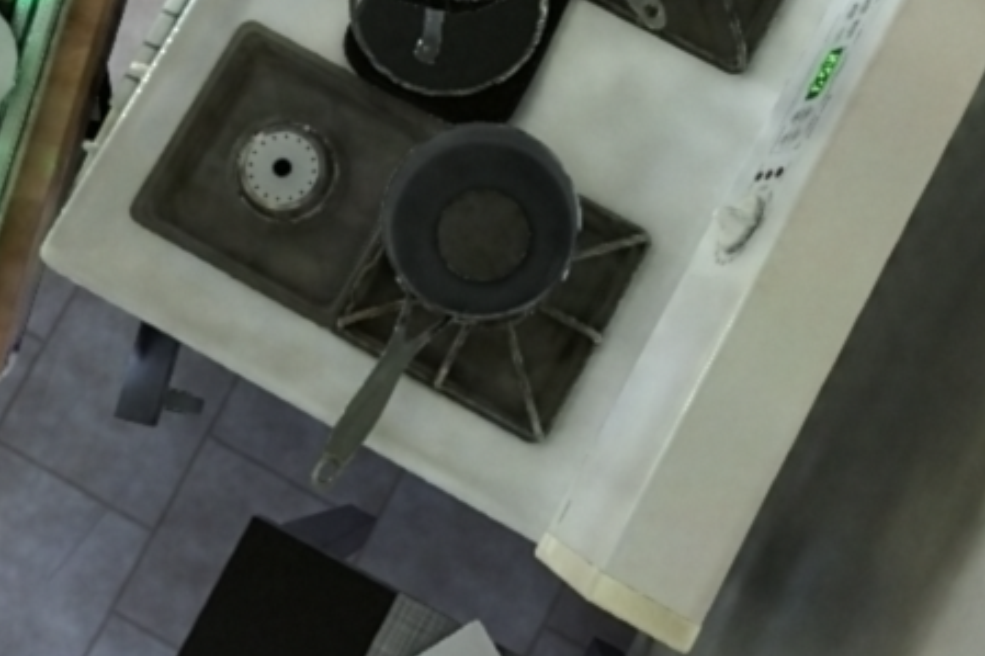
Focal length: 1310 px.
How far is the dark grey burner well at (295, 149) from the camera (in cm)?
122.7
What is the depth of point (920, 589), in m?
0.964
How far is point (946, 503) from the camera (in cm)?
100.6
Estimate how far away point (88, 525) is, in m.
2.064
